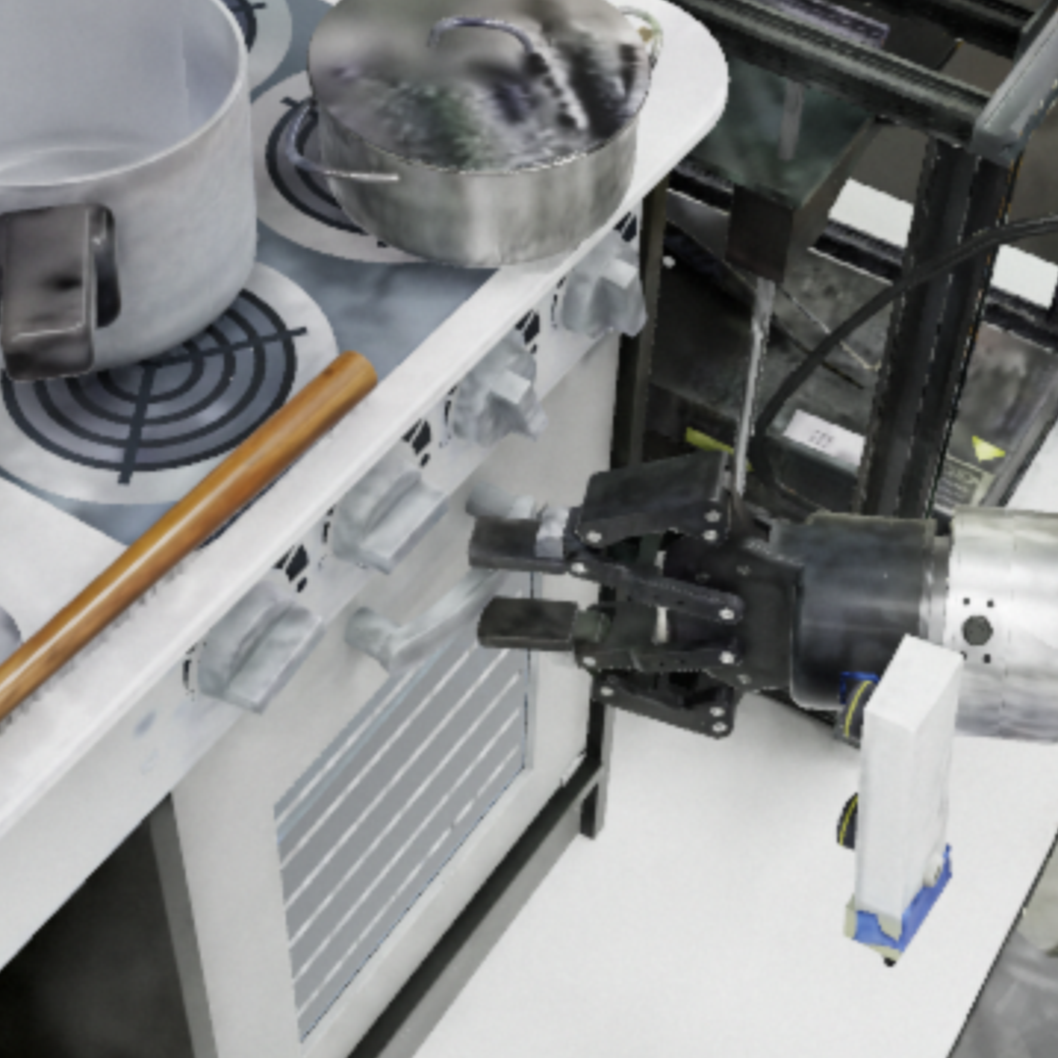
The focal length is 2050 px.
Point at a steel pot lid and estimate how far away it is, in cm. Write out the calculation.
Pixel: (381, 54)
Opposite edges: (309, 66), (648, 66)
Size in pixels = 648 - 309 = 339 px
Actual size: about 11.8 cm
Distance = focal length * actual size / size in pixels = 2050 * 11.8 / 339 = 71.4 cm
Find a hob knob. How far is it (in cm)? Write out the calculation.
Pixel: (249, 640)
Opposite edges: (215, 700), (294, 598)
Size in pixels = sqrt((294 - 215)^2 + (700 - 598)^2) = 129 px
Actual size: about 4.1 cm
Distance = focal length * actual size / size in pixels = 2050 * 4.1 / 129 = 65.2 cm
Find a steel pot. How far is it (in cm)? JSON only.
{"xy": [443, 210], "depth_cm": 70.1}
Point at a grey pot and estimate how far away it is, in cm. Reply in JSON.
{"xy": [42, 219], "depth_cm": 60.4}
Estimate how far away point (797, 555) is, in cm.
75.6
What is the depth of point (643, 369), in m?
0.908
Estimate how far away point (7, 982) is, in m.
0.847
